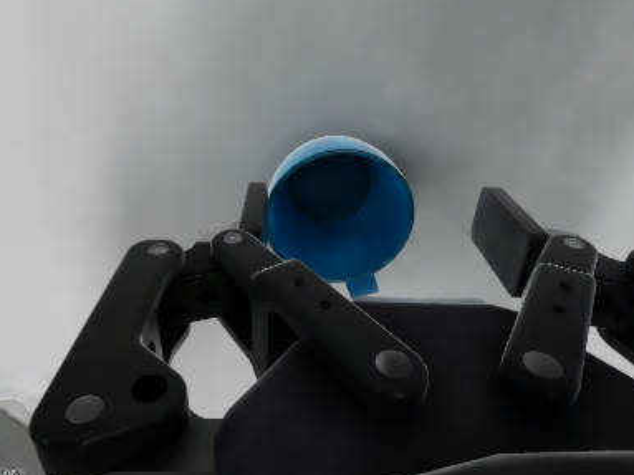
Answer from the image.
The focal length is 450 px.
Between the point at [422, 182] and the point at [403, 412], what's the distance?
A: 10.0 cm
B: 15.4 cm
B
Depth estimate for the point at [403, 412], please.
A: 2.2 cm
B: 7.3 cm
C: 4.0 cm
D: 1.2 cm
B
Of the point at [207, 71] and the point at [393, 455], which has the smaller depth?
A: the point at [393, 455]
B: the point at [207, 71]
A
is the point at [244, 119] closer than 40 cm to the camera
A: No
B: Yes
B
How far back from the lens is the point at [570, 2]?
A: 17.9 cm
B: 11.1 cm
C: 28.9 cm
A
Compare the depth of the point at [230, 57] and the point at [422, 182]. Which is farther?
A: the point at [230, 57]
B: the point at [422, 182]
B
